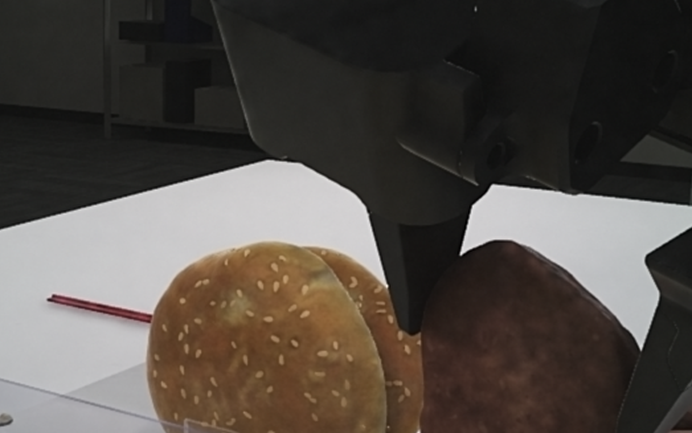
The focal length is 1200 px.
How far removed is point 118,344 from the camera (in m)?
0.57

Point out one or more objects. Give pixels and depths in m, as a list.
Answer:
- brown meat patty (537, 329): 0.282 m
- sesame bun (279, 379): 0.363 m

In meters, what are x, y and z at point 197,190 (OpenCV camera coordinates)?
(-0.121, -0.022, 0.976)

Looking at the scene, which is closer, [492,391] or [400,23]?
[400,23]

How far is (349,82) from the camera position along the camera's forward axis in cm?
17.2

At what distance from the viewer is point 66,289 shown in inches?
26.10

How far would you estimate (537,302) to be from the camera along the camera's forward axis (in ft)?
0.93

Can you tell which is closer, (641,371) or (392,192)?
(392,192)

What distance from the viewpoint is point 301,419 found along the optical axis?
363mm

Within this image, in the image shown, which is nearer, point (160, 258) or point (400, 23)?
point (400, 23)

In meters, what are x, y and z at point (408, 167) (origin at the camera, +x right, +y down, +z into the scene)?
(0.009, -0.007, 0.179)

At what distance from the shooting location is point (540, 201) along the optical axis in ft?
3.21

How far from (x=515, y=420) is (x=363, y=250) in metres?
0.50

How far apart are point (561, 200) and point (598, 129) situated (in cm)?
83.0

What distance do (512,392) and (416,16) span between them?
0.13 meters

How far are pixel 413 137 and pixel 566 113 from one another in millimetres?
23

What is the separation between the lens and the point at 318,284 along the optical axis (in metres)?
0.37

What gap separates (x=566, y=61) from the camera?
0.16 meters
